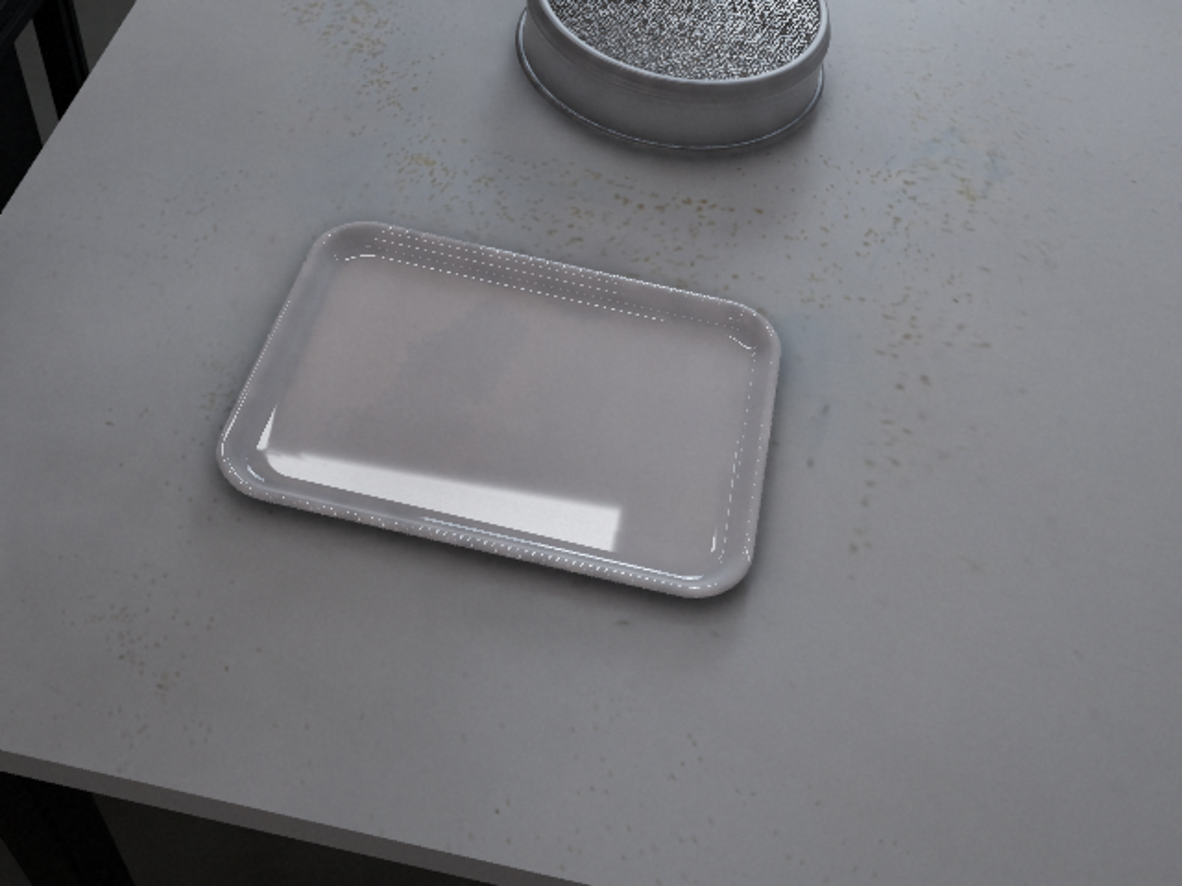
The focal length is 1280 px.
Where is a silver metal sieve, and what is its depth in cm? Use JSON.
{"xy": [763, 115], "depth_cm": 79.8}
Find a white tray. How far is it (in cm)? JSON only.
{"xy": [588, 416], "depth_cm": 65.9}
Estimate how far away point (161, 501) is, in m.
0.602
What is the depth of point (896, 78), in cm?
87.8
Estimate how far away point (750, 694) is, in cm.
57.6
